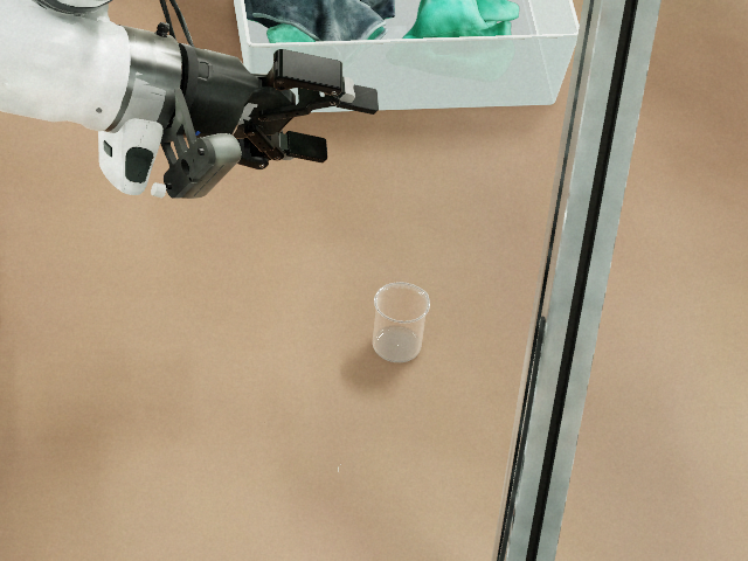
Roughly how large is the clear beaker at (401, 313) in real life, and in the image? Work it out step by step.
Actual size ≈ 7.2 cm
Edge pixels: (400, 362), (402, 281)
Size in the image = sqrt((402 - 400)^2 + (362 - 281)^2) = 81 px
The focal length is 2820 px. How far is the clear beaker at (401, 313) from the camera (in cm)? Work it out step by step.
Distance = focal length * actual size / size in the image = 2820 * 7.2 / 81 = 250.7 cm
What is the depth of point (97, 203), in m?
2.64
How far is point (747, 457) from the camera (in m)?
2.48
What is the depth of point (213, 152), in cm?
224.0
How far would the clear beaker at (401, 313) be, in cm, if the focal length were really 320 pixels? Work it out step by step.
Distance = focal length * actual size / size in the image = 320 * 7.2 / 81 = 28.4 cm
